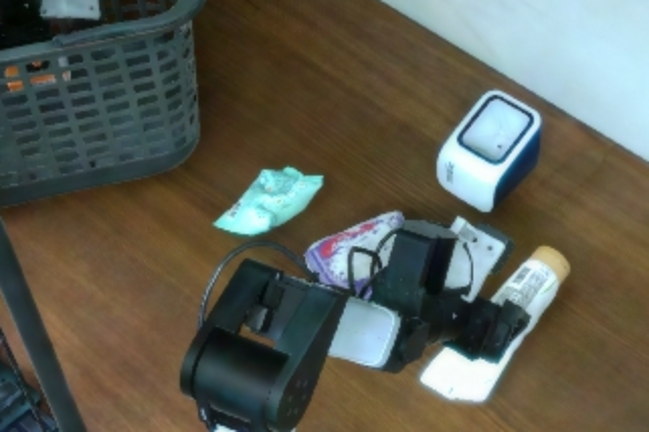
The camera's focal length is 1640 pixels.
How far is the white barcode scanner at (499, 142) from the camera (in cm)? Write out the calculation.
Physical span ≈ 14.0 cm
Edge pixels: (456, 197), (528, 107)
Apparent span = √((528 − 456)² + (197 − 107)²) = 115 px
Depth = focal length × physical span ÷ apparent span = 1640 × 14.0 ÷ 115 = 199.7 cm
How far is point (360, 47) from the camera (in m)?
2.19
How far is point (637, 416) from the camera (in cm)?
177.8
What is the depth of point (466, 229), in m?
1.68
